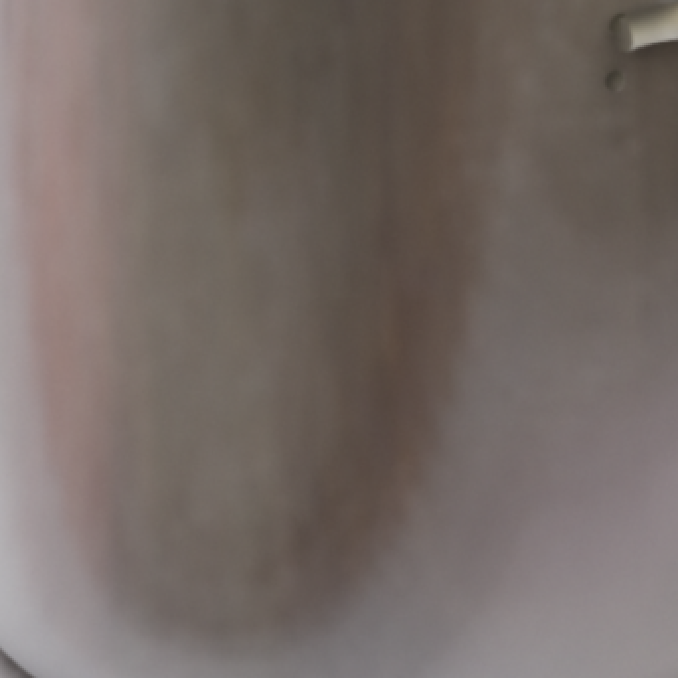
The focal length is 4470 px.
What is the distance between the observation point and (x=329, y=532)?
1.624m

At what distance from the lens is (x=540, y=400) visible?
1609mm

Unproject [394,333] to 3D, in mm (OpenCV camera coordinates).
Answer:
(20, -2, 1582)

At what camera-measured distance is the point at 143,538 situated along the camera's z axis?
1650 millimetres

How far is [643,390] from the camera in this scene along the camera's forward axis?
64.25 inches

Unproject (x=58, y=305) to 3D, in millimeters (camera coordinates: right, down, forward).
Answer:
(-102, -12, 1624)

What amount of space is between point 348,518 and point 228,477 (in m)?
0.046

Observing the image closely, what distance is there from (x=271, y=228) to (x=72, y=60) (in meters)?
0.092

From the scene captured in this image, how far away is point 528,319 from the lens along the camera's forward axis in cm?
159.0

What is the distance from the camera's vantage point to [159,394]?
5.297 ft

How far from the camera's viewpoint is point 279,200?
5.112 feet

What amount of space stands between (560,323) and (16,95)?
21.0cm

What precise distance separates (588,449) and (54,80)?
0.238 meters

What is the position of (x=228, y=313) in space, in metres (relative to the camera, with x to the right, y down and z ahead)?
(-0.039, -0.009, 1.586)

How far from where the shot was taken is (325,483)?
1614mm

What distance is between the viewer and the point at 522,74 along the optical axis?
1.538 m
